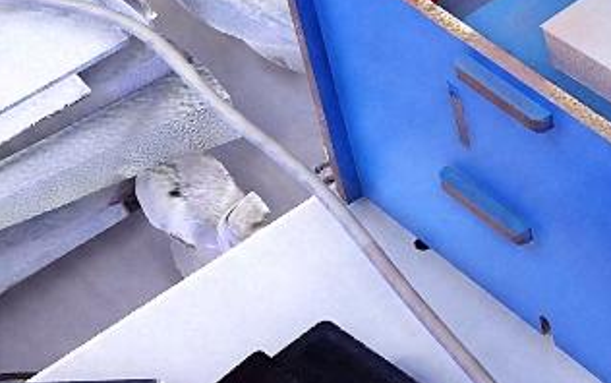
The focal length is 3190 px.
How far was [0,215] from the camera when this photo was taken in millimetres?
1120

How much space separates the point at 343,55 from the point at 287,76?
21.8 cm

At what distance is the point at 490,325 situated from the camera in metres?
1.015

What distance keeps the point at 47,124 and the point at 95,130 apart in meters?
0.017

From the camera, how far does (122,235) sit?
46.91 inches

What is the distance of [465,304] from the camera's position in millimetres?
1025

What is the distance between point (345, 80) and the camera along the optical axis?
103.3cm

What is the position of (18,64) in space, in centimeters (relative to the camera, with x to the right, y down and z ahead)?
(-10.2, -4.5, 113.0)

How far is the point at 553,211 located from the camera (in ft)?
3.112

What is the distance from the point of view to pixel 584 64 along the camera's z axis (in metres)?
0.911

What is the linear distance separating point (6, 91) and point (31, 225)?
2.56 inches

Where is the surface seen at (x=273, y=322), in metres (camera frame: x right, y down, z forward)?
(-0.010, 0.042, 1.038)

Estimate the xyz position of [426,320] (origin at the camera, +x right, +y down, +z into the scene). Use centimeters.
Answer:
(3.7, 3.9, 97.8)

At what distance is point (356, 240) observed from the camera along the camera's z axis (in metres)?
1.009

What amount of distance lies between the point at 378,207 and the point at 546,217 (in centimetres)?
12.2

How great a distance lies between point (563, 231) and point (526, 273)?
0.044 metres

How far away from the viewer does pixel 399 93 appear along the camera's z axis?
1001mm

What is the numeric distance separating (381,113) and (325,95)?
0.028 m
